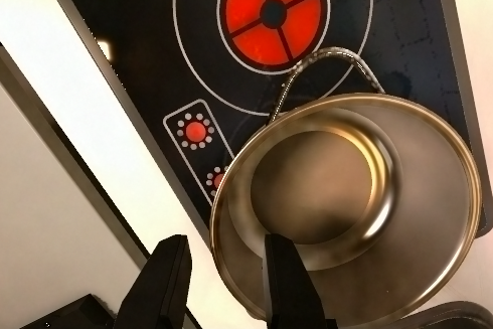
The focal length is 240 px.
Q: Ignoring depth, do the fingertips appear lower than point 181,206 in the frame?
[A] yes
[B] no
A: A
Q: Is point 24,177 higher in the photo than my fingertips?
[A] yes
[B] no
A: A
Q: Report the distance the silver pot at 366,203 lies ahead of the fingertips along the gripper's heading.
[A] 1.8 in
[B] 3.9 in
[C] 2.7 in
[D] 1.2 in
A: A
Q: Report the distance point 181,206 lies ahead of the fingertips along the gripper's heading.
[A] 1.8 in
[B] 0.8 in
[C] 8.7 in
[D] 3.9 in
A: A
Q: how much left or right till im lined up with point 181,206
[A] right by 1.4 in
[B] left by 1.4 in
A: B
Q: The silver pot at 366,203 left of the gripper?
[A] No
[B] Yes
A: A
